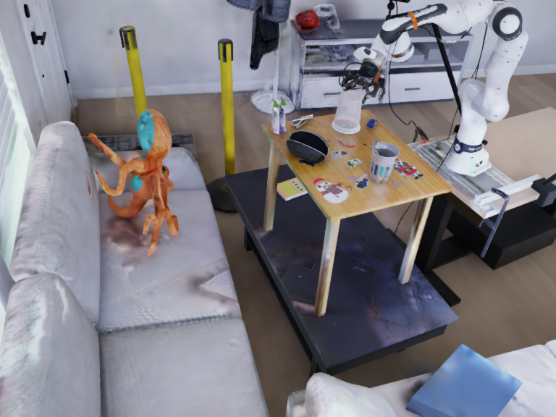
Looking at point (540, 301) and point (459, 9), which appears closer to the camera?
point (459, 9)

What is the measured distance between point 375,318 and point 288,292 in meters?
0.366

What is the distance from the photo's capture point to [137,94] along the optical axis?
2773 mm

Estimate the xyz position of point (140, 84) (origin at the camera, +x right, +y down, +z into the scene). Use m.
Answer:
(-0.746, -0.677, 2.746)

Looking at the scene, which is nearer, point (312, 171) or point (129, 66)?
point (312, 171)

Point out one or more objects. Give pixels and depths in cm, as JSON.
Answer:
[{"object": "silver cup", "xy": [377, 175], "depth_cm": 171.3}, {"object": "barrier post", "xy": [229, 116], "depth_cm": 278.6}, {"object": "blue box", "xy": [462, 377], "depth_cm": 170.6}, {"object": "clear cup", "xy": [352, 103], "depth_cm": 189.1}, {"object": "black glasses case", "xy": [312, 148], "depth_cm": 178.2}]

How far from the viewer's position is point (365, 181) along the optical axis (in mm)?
1744

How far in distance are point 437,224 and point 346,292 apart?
65.3 cm

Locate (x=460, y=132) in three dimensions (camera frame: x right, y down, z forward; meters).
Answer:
(0.795, -0.333, 2.106)

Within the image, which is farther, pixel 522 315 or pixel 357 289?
pixel 522 315

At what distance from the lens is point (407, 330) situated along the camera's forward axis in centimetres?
190.8

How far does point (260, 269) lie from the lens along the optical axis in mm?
2665

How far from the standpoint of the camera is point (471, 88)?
6.599 ft

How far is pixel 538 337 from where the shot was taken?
7.864 feet

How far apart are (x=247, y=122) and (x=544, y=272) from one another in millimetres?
2325

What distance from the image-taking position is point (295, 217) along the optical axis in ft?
7.851

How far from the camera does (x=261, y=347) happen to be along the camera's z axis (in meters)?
2.287

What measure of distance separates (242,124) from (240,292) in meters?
1.683
